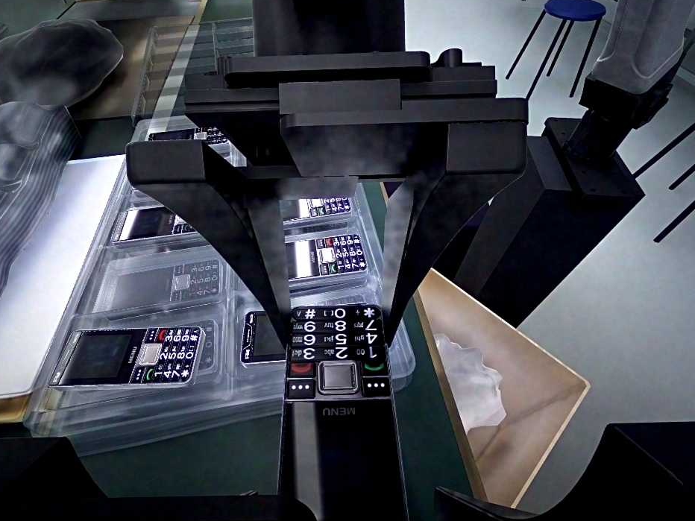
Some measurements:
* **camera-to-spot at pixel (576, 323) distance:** 1.21 m
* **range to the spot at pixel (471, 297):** 0.74 m
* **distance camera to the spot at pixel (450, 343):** 0.74 m
